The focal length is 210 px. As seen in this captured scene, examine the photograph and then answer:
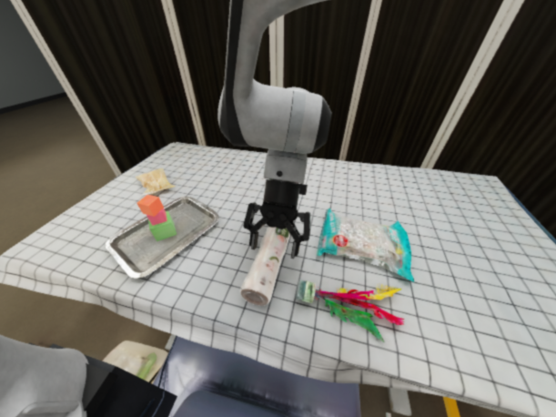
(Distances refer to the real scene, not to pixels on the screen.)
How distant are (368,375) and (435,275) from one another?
0.884 feet

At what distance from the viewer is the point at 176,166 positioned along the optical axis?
84.9cm

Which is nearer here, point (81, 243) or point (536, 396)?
point (536, 396)

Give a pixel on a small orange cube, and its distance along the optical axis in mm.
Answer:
[153,205], 488 mm

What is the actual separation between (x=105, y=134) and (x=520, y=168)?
1.89m

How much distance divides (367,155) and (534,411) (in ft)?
4.04

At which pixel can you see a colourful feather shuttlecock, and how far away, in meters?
[308,289], 0.411 meters

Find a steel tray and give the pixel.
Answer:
[129,245]

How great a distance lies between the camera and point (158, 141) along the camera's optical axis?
122.9 cm

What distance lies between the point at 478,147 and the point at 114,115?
171.7 cm

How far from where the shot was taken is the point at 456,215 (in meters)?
0.63

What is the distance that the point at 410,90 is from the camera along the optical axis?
40.26 inches

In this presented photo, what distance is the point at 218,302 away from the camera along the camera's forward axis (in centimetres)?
43.3

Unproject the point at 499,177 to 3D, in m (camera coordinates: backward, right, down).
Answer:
(-0.913, 0.945, -0.134)

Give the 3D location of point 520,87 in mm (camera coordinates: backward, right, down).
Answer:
(-766, 870, -434)

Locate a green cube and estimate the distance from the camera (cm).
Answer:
(167, 227), 53.7 cm

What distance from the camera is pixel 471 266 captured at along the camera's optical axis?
499 mm

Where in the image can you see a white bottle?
(274,244)

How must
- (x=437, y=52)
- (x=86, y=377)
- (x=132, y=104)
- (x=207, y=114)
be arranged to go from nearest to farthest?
(x=86, y=377), (x=437, y=52), (x=132, y=104), (x=207, y=114)

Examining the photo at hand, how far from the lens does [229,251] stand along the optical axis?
529 millimetres

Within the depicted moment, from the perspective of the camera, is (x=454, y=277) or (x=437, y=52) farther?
(x=437, y=52)

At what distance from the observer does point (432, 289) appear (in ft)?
1.50
